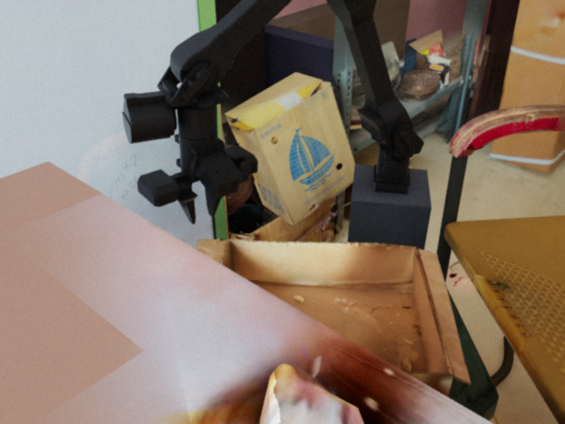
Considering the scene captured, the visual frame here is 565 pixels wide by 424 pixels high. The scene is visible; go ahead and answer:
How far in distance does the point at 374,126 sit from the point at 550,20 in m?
1.193

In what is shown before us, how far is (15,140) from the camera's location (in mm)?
846

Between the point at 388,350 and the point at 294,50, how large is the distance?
101.8cm

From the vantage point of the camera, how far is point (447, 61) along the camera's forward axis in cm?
201.9

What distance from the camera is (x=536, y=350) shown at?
0.687 meters

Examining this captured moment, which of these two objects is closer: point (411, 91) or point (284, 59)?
point (284, 59)

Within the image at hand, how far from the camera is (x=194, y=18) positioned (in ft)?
3.374

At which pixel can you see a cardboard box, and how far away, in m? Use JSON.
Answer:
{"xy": [282, 133], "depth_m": 1.278}

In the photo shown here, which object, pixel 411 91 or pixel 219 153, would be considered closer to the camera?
pixel 219 153

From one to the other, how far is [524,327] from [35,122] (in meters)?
0.754

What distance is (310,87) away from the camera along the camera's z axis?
1310 mm

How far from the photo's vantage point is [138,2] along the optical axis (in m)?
0.926

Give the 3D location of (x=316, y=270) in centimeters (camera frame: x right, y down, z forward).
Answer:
(4.7, 8.1, 78.4)

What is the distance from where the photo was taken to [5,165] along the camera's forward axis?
2.783ft

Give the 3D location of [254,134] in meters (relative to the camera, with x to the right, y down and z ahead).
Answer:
(-0.061, -0.172, 1.256)

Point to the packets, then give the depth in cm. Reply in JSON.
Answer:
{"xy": [432, 54], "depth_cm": 215.4}

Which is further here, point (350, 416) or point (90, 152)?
point (90, 152)

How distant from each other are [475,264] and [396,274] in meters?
0.140

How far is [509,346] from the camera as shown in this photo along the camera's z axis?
1.305 m
